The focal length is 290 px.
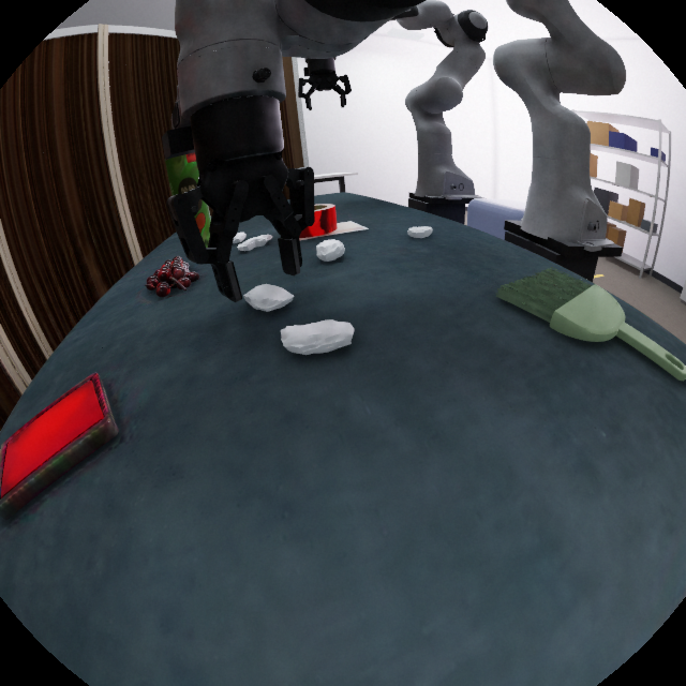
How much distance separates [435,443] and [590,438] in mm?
93

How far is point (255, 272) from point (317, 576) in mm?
348

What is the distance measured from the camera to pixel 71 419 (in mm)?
143

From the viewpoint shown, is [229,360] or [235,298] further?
[235,298]

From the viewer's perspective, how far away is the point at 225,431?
152mm

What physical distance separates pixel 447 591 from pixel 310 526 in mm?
61

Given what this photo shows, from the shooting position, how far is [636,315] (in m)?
0.21

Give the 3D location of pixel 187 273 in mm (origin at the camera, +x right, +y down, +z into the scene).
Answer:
(-225, -100, 375)

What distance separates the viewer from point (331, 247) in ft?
1.18

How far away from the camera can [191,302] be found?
12.23 inches

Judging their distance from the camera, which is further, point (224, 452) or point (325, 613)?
point (224, 452)

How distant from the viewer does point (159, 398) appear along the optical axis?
0.18m

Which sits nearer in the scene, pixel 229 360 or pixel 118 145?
pixel 229 360

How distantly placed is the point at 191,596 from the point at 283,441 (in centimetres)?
9.1

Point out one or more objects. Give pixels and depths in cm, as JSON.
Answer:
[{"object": "larger white paper scrap", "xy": [270, 302], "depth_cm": 25.7}, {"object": "small green hand brush", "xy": [560, 307], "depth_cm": 20.7}, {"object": "red flat case", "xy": [88, 414], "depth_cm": 14.8}]

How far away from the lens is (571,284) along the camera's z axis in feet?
0.79

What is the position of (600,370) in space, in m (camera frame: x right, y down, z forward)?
(0.188, 0.020, 0.156)

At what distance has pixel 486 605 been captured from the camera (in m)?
0.07
